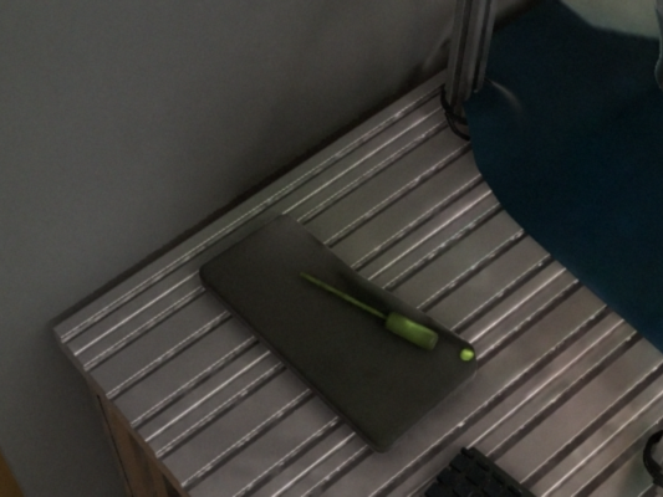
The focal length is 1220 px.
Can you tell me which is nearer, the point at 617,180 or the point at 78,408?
the point at 617,180

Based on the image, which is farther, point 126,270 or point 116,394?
point 126,270

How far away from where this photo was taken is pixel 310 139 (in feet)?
4.459

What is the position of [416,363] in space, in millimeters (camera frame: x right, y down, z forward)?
(81, 110, 1166)

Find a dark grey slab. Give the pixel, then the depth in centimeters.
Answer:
(386, 394), 114.8 centimeters

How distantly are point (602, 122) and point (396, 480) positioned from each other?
484 mm

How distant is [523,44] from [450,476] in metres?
0.557

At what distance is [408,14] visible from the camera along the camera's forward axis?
4.336 ft

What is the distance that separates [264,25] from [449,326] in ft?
1.136

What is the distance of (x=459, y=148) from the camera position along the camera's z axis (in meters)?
1.341

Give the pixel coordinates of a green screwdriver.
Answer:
[408,328]

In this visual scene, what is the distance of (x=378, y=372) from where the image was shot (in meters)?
1.160

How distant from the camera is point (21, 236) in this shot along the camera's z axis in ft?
3.672

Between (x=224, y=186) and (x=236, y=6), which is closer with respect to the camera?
(x=236, y=6)

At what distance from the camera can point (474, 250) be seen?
4.160 feet

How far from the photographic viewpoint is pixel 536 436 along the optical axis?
1.154 meters

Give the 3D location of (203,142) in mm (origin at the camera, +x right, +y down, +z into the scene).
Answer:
(-127, -106, 1218)

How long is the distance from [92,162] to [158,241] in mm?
187

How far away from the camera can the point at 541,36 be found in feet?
4.691
